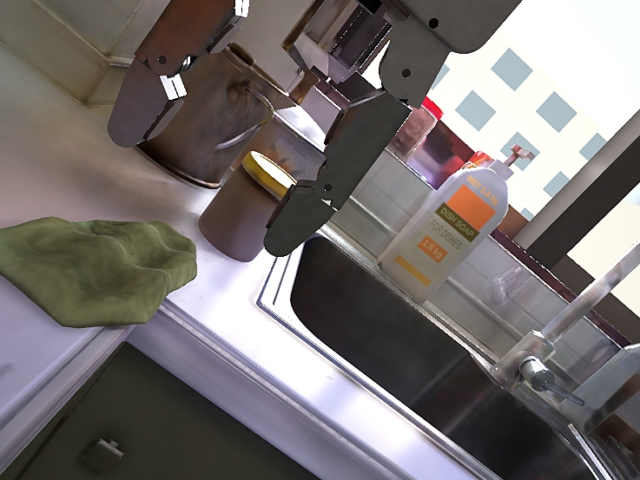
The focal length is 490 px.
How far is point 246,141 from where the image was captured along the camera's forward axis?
56.5cm

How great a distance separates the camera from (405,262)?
824mm

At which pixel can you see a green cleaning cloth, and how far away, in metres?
(46, 259), 0.252 metres

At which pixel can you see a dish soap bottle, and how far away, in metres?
(428, 237), 0.812 metres

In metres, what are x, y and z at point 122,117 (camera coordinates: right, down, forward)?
(-0.120, -0.074, 0.298)

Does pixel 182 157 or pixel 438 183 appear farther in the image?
pixel 438 183

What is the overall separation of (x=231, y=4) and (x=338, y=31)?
19.3 centimetres

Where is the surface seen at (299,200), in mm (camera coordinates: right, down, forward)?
(-13, -25, 311)

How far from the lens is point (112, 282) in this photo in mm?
287

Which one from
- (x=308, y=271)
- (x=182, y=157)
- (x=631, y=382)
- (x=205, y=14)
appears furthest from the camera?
(x=631, y=382)

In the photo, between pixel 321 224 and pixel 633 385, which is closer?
pixel 321 224

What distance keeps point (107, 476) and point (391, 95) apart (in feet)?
1.187

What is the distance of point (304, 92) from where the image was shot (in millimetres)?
716

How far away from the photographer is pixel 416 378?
836mm

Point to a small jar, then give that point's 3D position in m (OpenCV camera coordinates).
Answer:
[238,202], at (-0.072, -0.033, 0.432)

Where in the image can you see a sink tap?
(638, 253)

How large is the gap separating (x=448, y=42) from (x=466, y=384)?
2.226ft

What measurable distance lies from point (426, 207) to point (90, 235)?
2.034ft

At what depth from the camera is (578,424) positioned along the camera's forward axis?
89.8 centimetres

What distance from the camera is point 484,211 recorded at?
796 mm

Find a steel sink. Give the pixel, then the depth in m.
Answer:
(371, 323), 0.815 m

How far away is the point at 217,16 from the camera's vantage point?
10.69 inches
